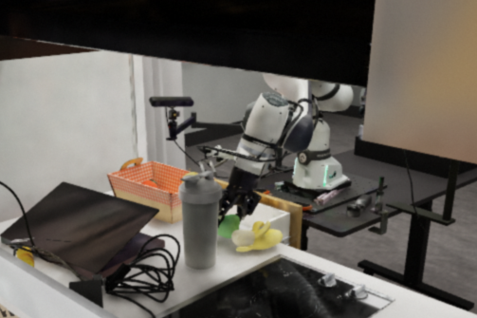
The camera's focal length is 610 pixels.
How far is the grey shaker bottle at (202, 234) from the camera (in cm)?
144.2
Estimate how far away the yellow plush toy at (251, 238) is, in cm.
156.2
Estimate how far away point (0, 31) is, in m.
1.027
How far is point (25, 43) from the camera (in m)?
1.105
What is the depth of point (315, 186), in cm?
221.4
